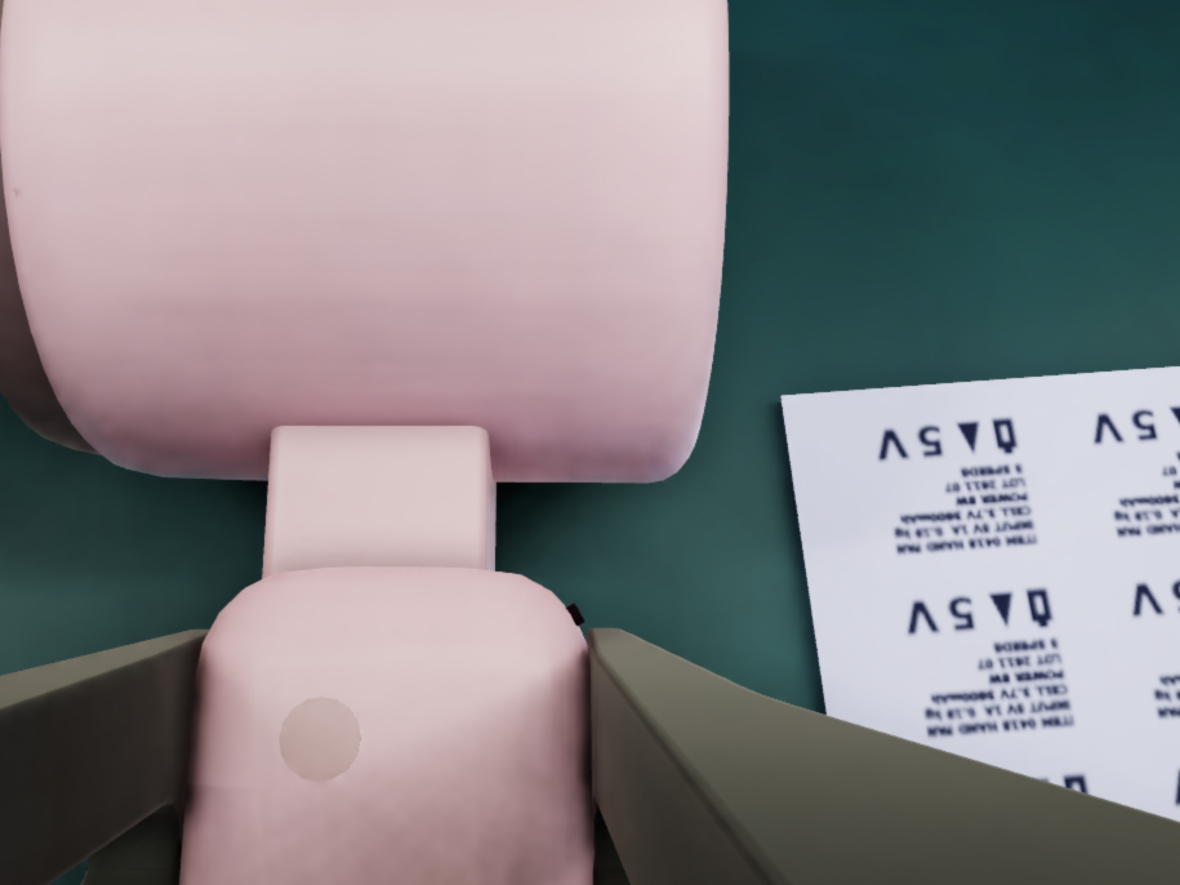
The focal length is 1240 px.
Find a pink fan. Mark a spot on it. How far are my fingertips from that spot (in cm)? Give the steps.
Where the fingertips would meet: pixel (409, 706), depth ≈ 9.7 cm
Pink fan: pixel (432, 59), depth ≈ 8.5 cm
Forward = object depth - fingertip depth = 8.5 - 9.7 = -1.2 cm
Right of the fingertips ≈ 0.3 cm
Down from the fingertips ≈ -4.8 cm
Straight-line distance = sqrt(forward^2 + right^2 + down^2) = sqrt((-1.2)^2 + 0.3^2 + (-4.8)^2) = 5.0 cm
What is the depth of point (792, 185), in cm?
14.8
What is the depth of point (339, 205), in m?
0.09
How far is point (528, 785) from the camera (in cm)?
7.9
